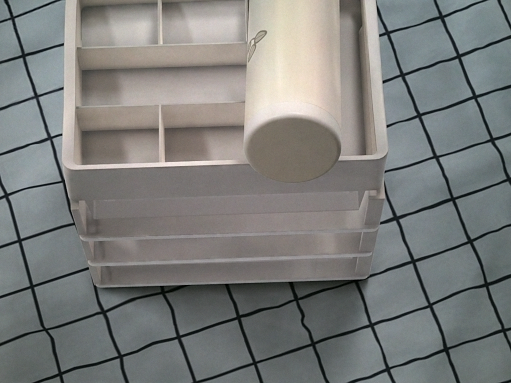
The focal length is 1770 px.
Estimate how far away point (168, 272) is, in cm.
137.8
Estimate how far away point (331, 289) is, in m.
1.38
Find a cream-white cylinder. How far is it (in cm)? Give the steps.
Location: (295, 38)
Endpoints: (246, 66), (340, 66)
Size in the image = 340 - 246 = 94 px
Real size ~ 6.1 cm
Distance from the camera = focal length * real size / size in the image = 1770 * 6.1 / 94 = 114.9 cm
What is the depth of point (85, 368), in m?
1.36
